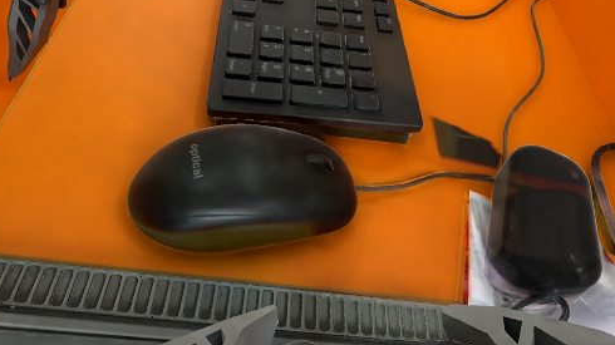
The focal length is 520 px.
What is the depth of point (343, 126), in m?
0.302
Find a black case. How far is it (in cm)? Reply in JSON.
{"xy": [547, 265], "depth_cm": 24.2}
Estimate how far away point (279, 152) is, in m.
0.247
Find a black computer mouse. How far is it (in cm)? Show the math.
Location: (171, 195)
Edge pixels: (126, 202), (349, 171)
Size in the image = √((349 - 126)² + (202 - 171)²) = 225 px
Physical size ≈ 10.8 cm
Distance = focal length × physical size / size in the image = 520 × 10.8 / 225 = 25.0 cm
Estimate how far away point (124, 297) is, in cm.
21.8
